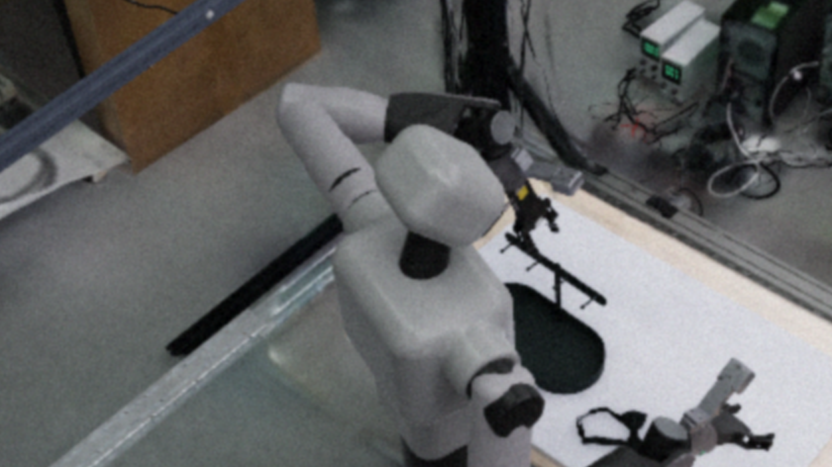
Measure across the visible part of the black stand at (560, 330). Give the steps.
Physical span ≈ 25.8 cm
Opposite edges: (548, 257), (572, 393)
Apparent span = √((572 - 548)² + (393 - 257)²) = 138 px
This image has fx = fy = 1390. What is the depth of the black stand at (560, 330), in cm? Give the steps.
Distance = focal length · physical span / apparent span = 1390 · 25.8 / 138 = 259.9 cm
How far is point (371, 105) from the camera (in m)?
2.38
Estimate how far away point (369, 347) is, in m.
2.08
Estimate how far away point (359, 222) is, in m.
2.13
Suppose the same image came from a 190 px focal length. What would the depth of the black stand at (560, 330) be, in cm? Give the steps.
Distance = focal length · physical span / apparent span = 190 · 25.8 / 138 = 35.5 cm
